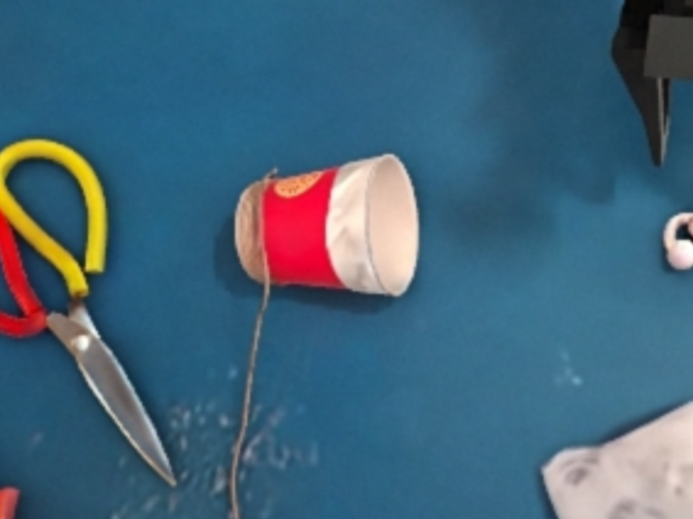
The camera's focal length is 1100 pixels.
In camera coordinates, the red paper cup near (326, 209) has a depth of 55.3 cm.
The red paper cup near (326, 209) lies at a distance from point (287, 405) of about 11.7 cm.
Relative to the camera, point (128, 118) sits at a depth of 68.0 cm.
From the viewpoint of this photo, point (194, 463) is 60.6 cm away.
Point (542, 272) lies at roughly 58.0 cm from the camera.
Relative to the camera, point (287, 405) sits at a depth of 60.0 cm.
